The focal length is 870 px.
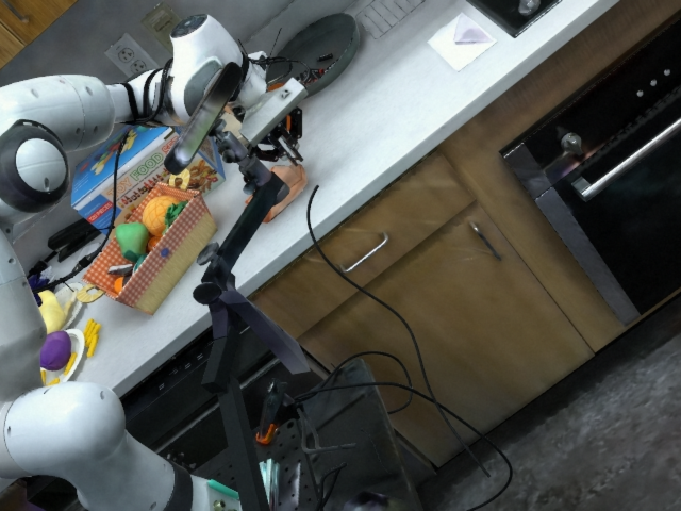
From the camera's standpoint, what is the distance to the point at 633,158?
1.644 m

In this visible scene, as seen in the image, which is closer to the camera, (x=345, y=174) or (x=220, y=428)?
(x=345, y=174)

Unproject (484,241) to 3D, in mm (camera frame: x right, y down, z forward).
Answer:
(279, -28, 1697)

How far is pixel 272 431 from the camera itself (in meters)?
1.426

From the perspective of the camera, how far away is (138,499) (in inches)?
45.85

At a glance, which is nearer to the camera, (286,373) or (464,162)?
(464,162)

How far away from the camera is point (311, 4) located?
2017mm

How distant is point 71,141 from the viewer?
3.963ft

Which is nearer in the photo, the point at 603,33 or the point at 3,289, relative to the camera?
the point at 3,289

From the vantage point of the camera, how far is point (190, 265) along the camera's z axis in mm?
1762

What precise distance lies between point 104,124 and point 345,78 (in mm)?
728

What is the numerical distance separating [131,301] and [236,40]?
0.700 metres

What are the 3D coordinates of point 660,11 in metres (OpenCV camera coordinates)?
(0.569, -0.434, 1.566)

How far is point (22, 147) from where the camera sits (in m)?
1.066

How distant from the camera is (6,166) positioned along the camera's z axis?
105.3 cm

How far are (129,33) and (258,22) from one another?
293 millimetres

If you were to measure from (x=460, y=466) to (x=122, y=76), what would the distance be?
4.093ft
